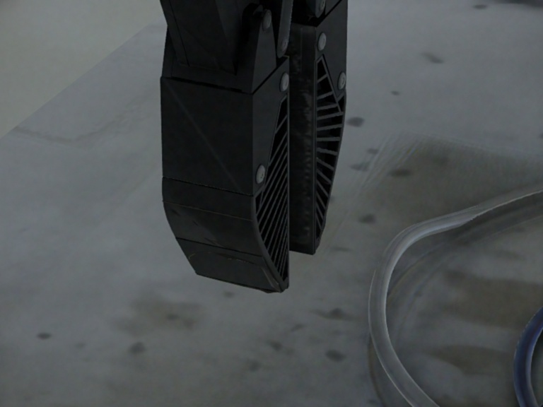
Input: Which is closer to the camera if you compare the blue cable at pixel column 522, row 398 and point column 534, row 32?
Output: the blue cable at pixel column 522, row 398
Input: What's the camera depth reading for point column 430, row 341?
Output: 641 mm
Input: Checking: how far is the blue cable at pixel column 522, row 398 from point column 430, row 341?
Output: 43 mm
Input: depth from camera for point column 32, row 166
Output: 734 mm
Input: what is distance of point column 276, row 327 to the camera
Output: 648 mm
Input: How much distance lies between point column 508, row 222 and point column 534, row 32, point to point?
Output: 145 mm
